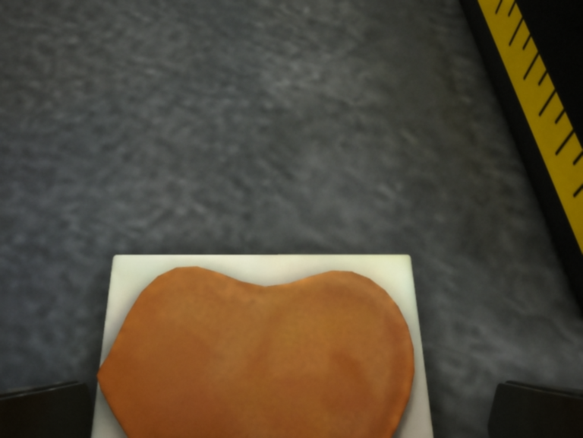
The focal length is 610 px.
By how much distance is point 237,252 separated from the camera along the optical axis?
126 mm

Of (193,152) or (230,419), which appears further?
(193,152)

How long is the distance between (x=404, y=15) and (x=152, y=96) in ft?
0.227

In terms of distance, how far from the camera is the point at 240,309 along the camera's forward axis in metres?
0.096

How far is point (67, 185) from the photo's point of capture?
0.131 meters

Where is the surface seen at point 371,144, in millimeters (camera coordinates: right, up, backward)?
(18, 17, -140)

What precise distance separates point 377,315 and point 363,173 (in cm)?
4.7

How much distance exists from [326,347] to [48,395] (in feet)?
0.134

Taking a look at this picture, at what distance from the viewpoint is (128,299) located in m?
0.100

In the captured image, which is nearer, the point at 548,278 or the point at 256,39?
the point at 548,278

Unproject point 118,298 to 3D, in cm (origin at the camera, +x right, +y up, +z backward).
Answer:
(-2.8, -1.3, -10.0)

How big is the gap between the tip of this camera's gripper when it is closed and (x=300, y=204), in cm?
4.4

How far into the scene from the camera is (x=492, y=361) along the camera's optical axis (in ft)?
0.389

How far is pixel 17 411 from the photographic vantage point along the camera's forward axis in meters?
0.077

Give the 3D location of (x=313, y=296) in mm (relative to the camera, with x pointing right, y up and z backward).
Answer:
(3, -12, -97)

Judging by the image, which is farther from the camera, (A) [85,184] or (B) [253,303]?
(A) [85,184]

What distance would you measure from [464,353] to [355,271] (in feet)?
0.106

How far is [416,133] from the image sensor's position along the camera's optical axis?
0.465 feet

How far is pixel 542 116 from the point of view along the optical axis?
0.129m

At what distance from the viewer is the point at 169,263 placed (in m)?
0.103

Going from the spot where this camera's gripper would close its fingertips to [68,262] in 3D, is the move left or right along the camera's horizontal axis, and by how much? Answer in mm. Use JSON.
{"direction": "left", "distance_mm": 45}

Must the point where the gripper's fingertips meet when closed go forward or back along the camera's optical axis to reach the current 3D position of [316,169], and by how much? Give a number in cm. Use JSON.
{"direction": "forward", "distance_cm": 3.2}

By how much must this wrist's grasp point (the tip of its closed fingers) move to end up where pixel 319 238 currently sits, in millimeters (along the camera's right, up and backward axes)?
(6, 28, -24)

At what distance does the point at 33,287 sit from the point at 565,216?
0.354 ft

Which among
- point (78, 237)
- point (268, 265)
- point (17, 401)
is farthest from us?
point (78, 237)

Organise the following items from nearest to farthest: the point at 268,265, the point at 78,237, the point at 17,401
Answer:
the point at 17,401
the point at 268,265
the point at 78,237
